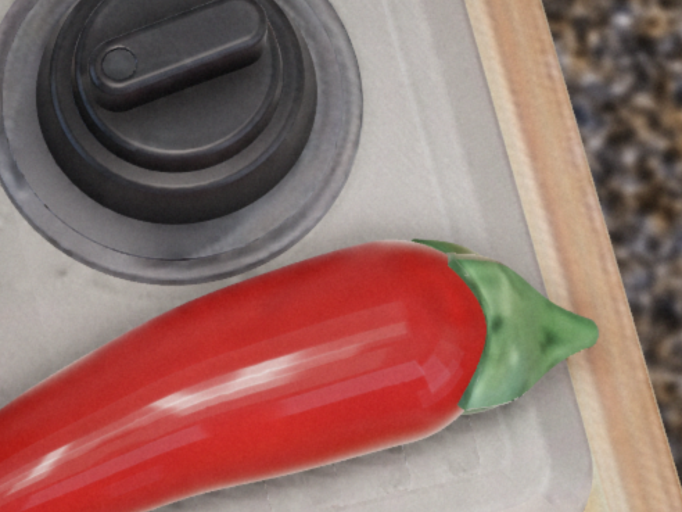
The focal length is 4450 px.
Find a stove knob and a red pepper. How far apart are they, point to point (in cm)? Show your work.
Stove knob: pixel (173, 139), depth ≈ 56.7 cm
Red pepper: pixel (264, 339), depth ≈ 54.9 cm
Gap in the image plane ≈ 2.8 cm
Depth gap = 56.7 - 54.9 = 1.8 cm
Straight-line distance = √(gap in the image plane² + depth gap²) = √(2.8² + 1.8²) = 3.3 cm
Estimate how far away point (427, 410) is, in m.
0.56
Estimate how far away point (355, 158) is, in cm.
58.3
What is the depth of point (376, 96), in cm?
58.6
